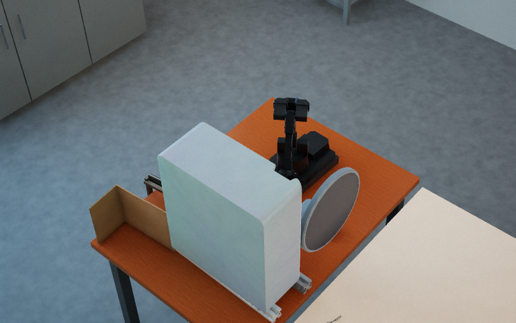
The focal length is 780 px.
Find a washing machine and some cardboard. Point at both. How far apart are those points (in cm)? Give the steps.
Washing machine: at (207, 176), depth ≈ 207.3 cm
Cardboard: at (120, 206), depth ≈ 251.1 cm
Difference in the image plane ≈ 32.4 cm
Depth difference = 251.1 - 207.3 = 43.8 cm
Total distance = √(difference in the image plane² + depth difference²) = √(32.4² + 43.8²) = 54.5 cm
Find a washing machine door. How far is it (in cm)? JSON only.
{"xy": [316, 221], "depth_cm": 223.3}
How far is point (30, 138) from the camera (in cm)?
392.5
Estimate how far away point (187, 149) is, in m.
2.145
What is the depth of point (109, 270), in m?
3.344
